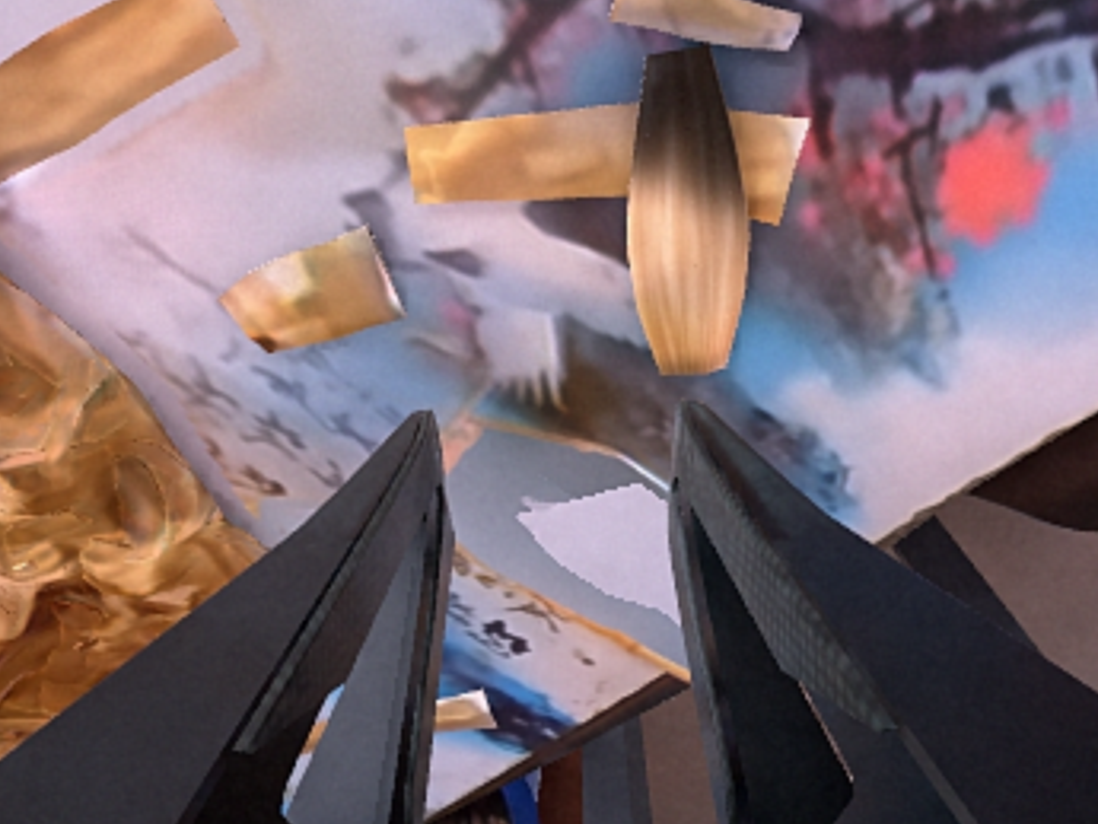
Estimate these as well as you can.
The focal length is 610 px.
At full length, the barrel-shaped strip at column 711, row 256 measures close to 0.091 metres.
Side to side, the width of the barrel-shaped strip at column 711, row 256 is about 0.032 metres.
